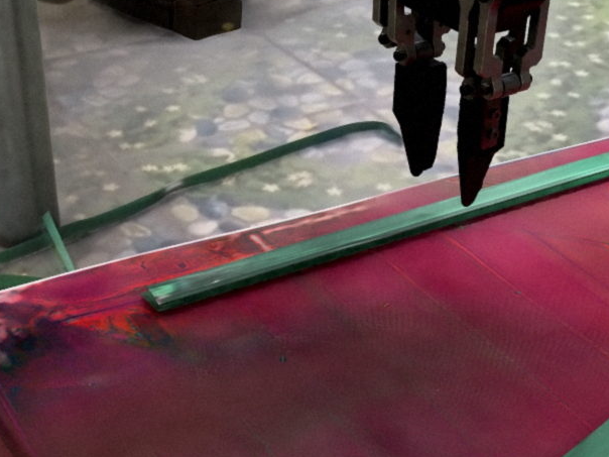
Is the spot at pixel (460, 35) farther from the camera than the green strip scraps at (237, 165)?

Nope

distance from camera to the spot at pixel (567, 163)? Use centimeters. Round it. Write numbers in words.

Seventy-four centimetres

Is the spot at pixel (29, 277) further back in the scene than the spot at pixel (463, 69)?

Yep

